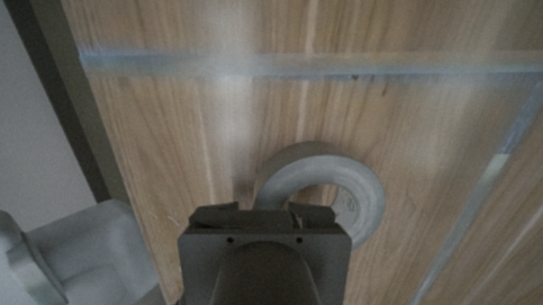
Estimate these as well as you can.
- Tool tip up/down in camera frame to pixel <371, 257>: down
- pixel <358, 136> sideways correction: 0.107 meters right
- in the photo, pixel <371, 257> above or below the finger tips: below
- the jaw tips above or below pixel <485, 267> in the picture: above
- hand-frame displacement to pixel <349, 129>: 0.096 meters right, 0.088 meters up and 0.012 meters forward
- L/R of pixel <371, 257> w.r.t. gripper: right
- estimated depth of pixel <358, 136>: 0.200 meters
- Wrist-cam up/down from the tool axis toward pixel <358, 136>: up
